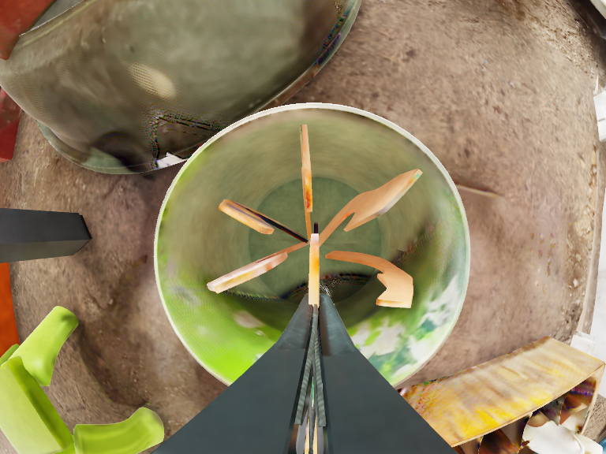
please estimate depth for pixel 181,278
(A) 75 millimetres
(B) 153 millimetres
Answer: B
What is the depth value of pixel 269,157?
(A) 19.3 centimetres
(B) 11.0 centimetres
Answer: A
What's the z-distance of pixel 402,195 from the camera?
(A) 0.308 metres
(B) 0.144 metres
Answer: B
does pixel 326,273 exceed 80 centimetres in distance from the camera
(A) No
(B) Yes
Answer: A
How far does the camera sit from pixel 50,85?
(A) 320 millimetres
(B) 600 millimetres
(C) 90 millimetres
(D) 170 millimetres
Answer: D
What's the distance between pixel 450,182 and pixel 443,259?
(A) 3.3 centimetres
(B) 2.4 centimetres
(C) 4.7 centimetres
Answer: C
